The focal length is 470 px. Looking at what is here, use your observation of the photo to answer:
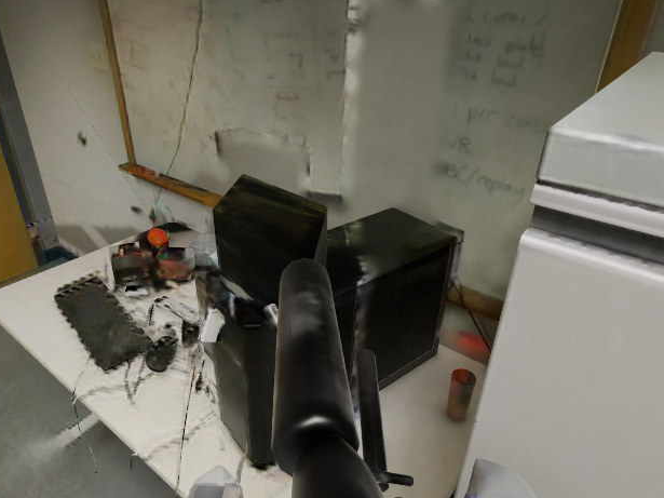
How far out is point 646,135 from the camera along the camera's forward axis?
24.3cm

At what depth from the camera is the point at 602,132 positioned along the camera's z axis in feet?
0.809

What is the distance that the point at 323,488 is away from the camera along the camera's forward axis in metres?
0.073

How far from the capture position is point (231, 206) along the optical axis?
2.901 ft

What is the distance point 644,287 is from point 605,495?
156 millimetres

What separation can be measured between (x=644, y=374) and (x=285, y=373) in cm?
25.6

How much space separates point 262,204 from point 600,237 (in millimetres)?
691

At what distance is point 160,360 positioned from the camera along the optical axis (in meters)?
1.267

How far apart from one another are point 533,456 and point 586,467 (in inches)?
1.33

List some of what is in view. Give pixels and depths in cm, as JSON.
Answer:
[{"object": "keyboard", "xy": [96, 306], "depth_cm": 148.5}, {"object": "black tripod", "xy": [325, 457], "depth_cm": 8.1}, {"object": "reddish-brown tumbler", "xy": [458, 409], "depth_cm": 114.9}]

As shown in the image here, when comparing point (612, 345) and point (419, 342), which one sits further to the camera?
point (419, 342)

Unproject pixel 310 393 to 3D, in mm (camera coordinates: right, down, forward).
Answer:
(-5, 28, 92)

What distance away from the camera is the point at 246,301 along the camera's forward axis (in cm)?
89.5

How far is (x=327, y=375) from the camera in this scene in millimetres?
99

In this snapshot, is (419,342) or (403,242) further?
(419,342)

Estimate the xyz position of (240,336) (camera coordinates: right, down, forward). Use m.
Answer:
(-0.173, 0.163, 0.872)

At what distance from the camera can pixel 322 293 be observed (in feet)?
0.444

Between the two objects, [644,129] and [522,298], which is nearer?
[644,129]
